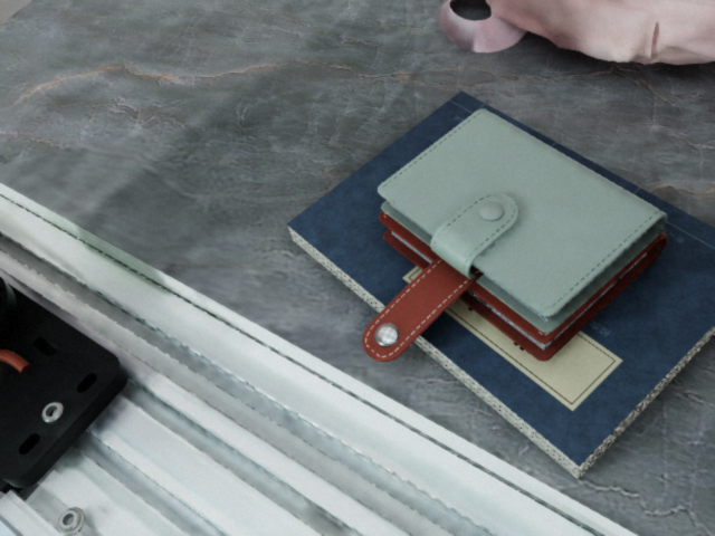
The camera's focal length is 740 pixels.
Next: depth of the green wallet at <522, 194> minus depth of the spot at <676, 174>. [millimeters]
-49 millimetres

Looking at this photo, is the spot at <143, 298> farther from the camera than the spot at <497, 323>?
yes

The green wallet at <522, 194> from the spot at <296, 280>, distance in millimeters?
120 millimetres

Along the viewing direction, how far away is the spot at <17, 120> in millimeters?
496 millimetres

